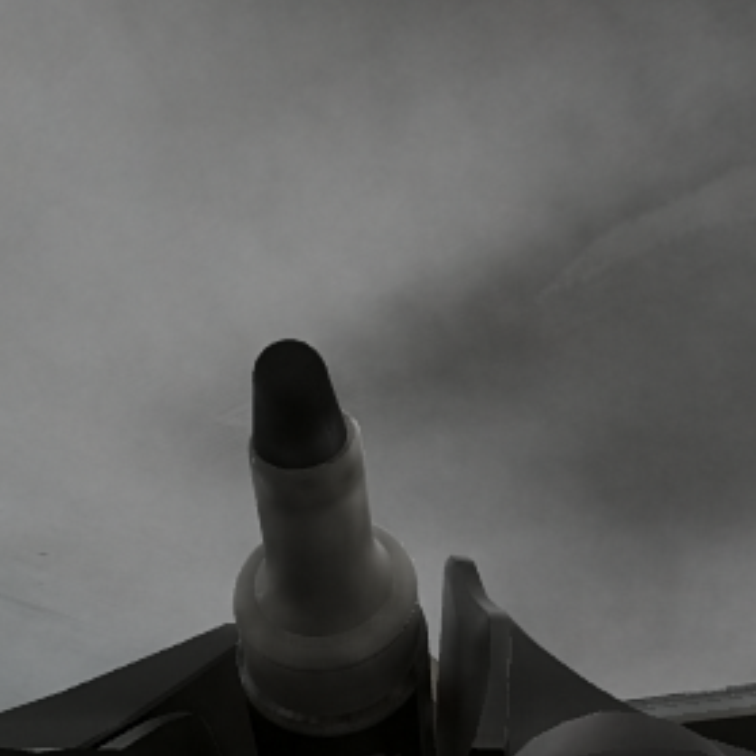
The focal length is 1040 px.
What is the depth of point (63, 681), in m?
0.364
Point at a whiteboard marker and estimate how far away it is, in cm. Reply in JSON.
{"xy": [329, 564], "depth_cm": 6.8}
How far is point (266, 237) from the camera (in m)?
0.149
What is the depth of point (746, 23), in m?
0.110
